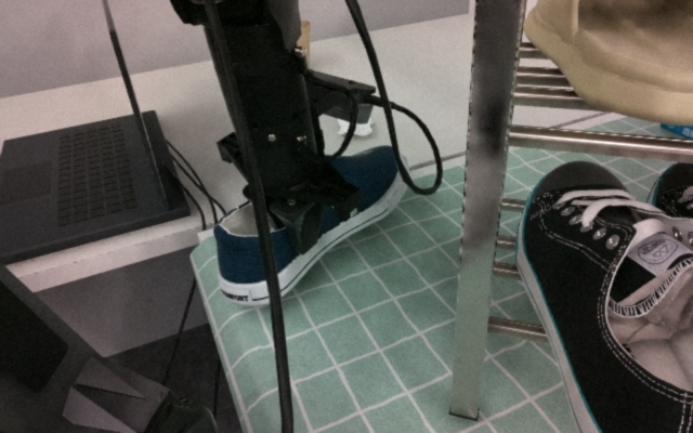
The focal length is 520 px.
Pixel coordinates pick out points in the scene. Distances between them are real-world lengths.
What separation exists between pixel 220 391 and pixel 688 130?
1155 millimetres

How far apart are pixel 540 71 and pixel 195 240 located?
44.7cm

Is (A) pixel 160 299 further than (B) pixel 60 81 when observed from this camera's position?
Yes

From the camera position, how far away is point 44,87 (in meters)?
1.050

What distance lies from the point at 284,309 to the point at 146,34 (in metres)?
0.831

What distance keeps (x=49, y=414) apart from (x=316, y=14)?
114.5 cm

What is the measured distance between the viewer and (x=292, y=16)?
1.058ft

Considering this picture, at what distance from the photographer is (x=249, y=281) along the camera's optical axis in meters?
0.441

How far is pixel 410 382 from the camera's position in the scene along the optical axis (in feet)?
1.341

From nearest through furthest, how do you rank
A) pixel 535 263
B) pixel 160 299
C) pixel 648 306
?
pixel 648 306
pixel 535 263
pixel 160 299

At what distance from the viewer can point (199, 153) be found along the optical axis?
78.7cm

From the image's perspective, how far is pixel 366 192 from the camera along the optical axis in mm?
521

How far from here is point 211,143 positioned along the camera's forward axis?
0.812m

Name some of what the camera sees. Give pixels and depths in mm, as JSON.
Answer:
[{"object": "metal shoe rack", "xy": [499, 58], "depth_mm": 224}, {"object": "laptop", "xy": [132, 187], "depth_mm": 678}]

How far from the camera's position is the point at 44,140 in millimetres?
815

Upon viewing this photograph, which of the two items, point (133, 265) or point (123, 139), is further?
point (133, 265)

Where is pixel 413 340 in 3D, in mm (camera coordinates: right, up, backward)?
(57, -105, -444)

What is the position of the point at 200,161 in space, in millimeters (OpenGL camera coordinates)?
(-213, 80, -764)
